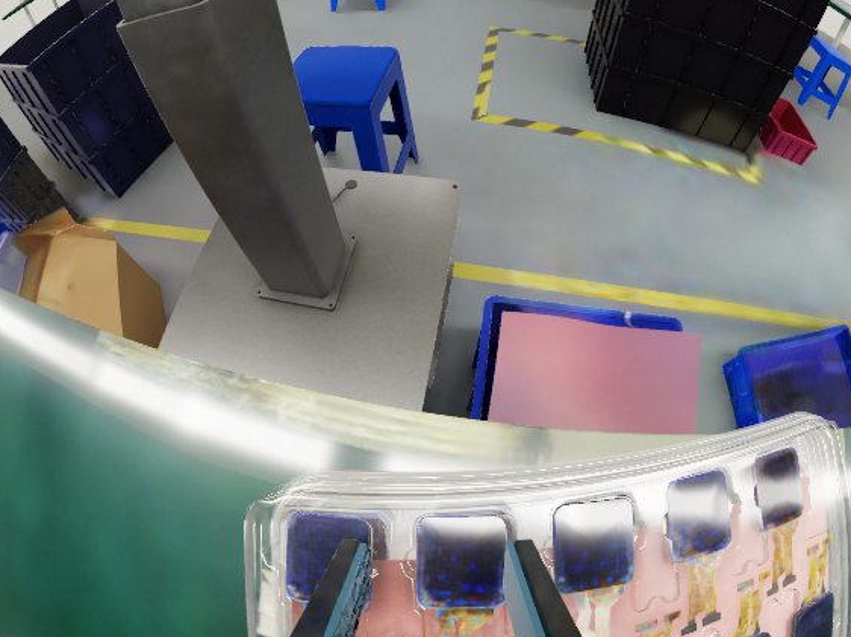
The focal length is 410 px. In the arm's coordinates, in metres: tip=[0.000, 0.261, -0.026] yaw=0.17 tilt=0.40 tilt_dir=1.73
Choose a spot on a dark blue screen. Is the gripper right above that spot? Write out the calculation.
Dark blue screen: pixel (826, 540)
Going straight down, the gripper lands at: (437, 558)
Error right in the picture ≈ 0.199 m
Error up in the picture ≈ -0.034 m (measured parallel to the ground, though from here the point appears above the landing spot)
Picture right, in the arm's axes = (cos(yaw), sin(yaw)) = (cos(0.17), sin(0.17)) = (0.986, 0.169)
Picture up, in the arm's axes = (-sin(yaw), cos(yaw)) = (-0.169, 0.986)
Move = error right * picture right + error up * picture up = 0.199 * (0.986, 0.169) + (-0.034) * (-0.169, 0.986) = (0.202, 0.000) m
Target = tip + move = (0.000, 0.261) + (0.202, 0.000) = (0.202, 0.261) m
Length of the move = sqrt(0.202^2 + 0.000^2) = 0.202 m
Lined up (within 0.02 m)? 0.202 >= 0.02, so no
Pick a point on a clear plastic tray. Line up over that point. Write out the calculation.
Clear plastic tray: pixel (515, 474)
Going straight down, the gripper lands at: (437, 558)
Error right in the picture ≈ 0.032 m
Error up in the picture ≈ 0.033 m
Picture right, in the arm's axes = (cos(yaw), sin(yaw)) = (cos(0.17), sin(0.17)) = (0.986, 0.169)
Picture up, in the arm's axes = (-sin(yaw), cos(yaw)) = (-0.169, 0.986)
Move = error right * picture right + error up * picture up = 0.032 * (0.986, 0.169) + 0.033 * (-0.169, 0.986) = (0.026, 0.038) m
Target = tip + move = (0.000, 0.261) + (0.026, 0.038) = (0.026, 0.299) m
Length of the move = sqrt(0.026^2 + 0.038^2) = 0.046 m
Lined up already (within 0.02 m)? 0.046 >= 0.02, so no
